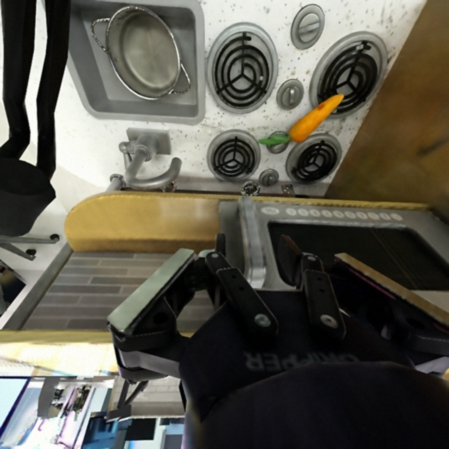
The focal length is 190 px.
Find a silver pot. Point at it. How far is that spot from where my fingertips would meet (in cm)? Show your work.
Where the fingertips would meet: pixel (251, 242), depth ≈ 17.2 cm
Silver pot: pixel (139, 64), depth ≈ 40.1 cm
Ahead = object depth - fingertip depth = 40.1 - 17.2 = 22.9 cm
Right of the fingertips ≈ -20.3 cm
Down from the fingertips ≈ -35.3 cm
Straight-line distance = √(ahead² + right² + down²) = √(22.9² + (-20.3)² + (-35.3)²) = 46.7 cm
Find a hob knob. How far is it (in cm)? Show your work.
Position in the image: (287, 100)
Opposite edges: (284, 90), (296, 102)
Span in the image = √((296 - 284)² + (102 - 90)²) = 17 px
Actual span ≈ 3.5 cm
Depth = focal length × actual span / span in the image = 190 × 3.5 / 17 = 39.1 cm
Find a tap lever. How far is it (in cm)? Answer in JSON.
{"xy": [127, 149], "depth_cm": 40.8}
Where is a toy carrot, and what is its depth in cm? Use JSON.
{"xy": [309, 119], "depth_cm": 38.5}
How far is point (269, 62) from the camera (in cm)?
34.7
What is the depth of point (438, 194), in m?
0.274
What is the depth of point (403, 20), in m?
0.315
